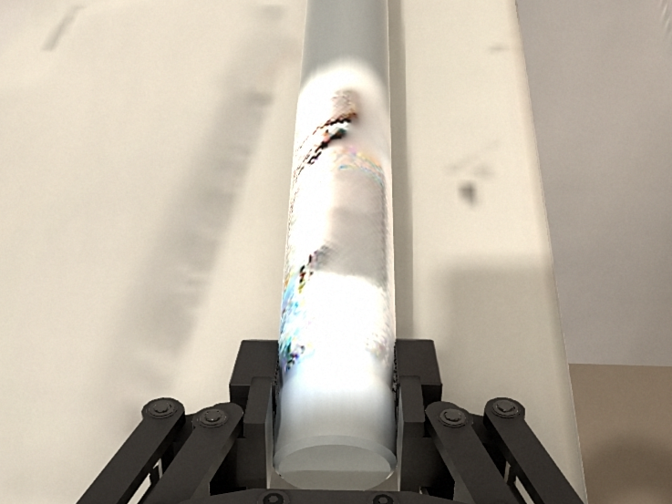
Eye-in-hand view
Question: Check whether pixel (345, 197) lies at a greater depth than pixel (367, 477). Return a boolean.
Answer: True

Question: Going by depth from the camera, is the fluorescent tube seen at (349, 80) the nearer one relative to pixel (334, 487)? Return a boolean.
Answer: False

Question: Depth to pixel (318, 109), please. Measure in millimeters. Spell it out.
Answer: Two hundred five millimetres.

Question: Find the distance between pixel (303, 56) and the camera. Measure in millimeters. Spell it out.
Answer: Two hundred thirty millimetres.

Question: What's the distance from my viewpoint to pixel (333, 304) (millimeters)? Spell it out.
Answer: One hundred sixty-six millimetres.

